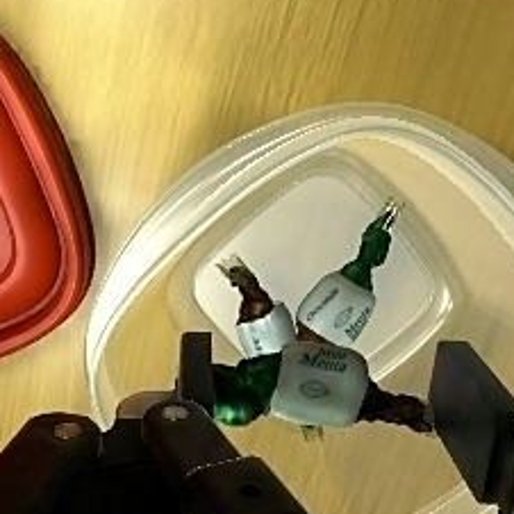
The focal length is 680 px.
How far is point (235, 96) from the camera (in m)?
0.210
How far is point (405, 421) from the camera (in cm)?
16.7
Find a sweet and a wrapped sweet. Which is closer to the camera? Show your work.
Sweet: pixel (280, 376), depth ≈ 16.5 cm
Wrapped sweet: pixel (351, 310), depth ≈ 21.4 cm
Depths: 16.5 < 21.4
Answer: sweet
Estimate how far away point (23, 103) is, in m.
0.198
